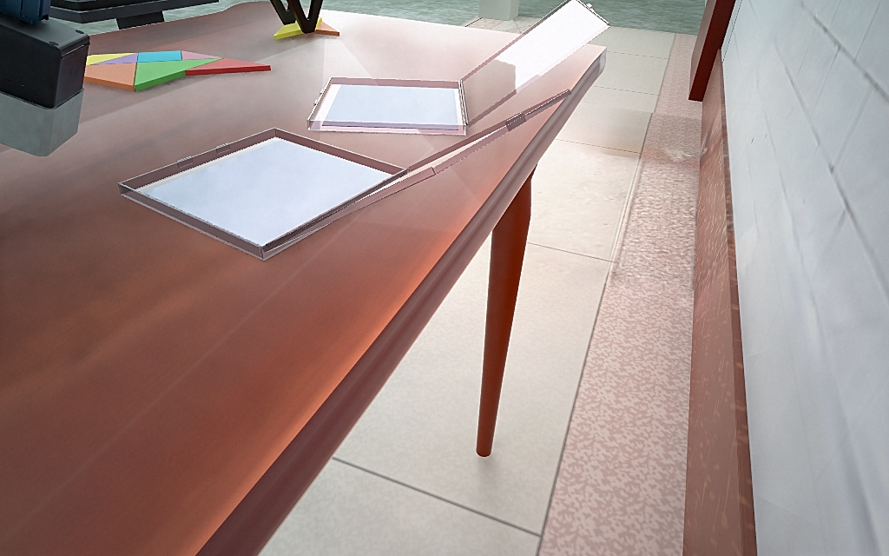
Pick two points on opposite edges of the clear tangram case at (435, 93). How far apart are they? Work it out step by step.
Physical size: about 19.1 cm
Edge pixels: (320, 131), (584, 45)
Size in pixels = sqrt((584 - 320)^2 + (131 - 45)^2) = 278 px
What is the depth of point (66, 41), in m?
0.213
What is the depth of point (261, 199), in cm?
31.3
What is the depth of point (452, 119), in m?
0.432
